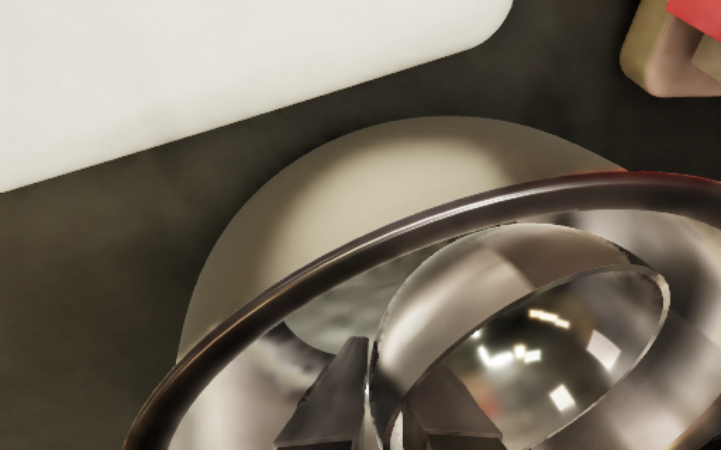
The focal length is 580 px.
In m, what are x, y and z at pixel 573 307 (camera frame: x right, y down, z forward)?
(0.048, 0.019, 0.129)

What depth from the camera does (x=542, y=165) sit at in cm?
8.2

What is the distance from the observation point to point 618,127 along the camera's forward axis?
0.132m

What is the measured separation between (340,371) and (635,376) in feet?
0.265

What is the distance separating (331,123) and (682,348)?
0.091 metres

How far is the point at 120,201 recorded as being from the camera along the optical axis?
112 mm

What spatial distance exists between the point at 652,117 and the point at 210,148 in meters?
0.099

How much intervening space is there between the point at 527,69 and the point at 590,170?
0.040m

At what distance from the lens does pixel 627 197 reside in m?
0.069

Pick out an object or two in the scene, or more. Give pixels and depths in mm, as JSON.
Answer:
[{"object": "small shiny metal bowl", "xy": [561, 348], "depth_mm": 133}]

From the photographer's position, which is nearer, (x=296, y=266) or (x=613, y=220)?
(x=296, y=266)

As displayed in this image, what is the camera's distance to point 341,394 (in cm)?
9.6

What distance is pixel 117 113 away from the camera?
0.304 ft

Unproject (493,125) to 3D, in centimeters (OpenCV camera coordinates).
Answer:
(2.3, -1.7, 10.0)

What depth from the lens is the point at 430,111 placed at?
116mm

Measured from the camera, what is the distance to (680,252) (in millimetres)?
114

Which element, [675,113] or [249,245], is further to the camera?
[675,113]

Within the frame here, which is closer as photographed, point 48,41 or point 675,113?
point 48,41
